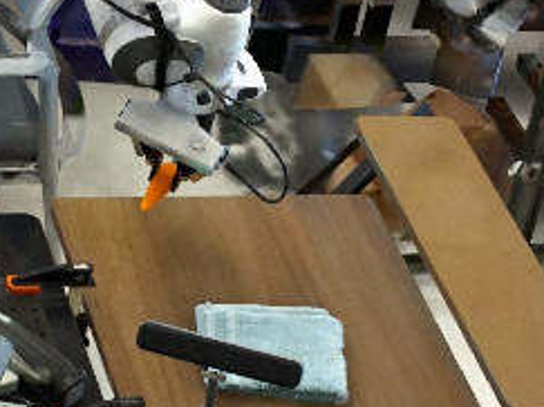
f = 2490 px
Checking: how far is the surface at (287, 269) from my camera right now in m? No need to be exact. Number only.

3.3

Checking: how far is the surface at (106, 43) from my camera right now in m? No need to be exact. Number only.

3.0

Checking: how far is the surface at (513, 311) from my camera right now in m? No need to be exact. Number only.

3.0

